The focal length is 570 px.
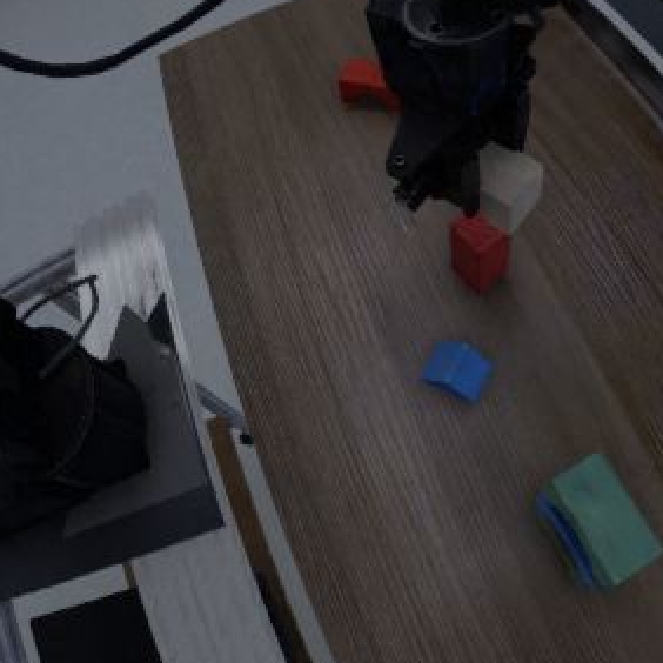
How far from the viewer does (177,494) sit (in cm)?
36.5

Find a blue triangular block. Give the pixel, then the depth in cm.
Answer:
(452, 372), 35.0 cm

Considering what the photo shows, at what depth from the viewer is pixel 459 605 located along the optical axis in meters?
0.313

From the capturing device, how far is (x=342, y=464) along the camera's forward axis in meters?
0.362

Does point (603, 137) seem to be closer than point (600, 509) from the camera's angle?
No

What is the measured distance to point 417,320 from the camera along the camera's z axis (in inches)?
15.32

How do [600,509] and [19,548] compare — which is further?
[19,548]

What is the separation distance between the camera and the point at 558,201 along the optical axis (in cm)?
40.3

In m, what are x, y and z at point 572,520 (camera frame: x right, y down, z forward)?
(0.110, 0.088, 0.239)

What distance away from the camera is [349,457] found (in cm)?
36.3

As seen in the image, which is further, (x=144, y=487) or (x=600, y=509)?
(x=144, y=487)

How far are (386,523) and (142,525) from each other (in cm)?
16.6

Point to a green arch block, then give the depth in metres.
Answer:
(574, 494), 0.241 metres

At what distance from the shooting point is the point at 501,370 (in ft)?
1.191

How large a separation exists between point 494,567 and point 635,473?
4.24 inches

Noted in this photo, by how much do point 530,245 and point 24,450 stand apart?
0.354 meters

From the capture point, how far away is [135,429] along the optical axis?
36.6 cm

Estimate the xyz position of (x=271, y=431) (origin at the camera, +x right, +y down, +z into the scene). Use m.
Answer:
(-0.041, 0.067, 0.381)

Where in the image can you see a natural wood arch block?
(520, 172)

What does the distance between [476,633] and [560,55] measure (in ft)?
1.592
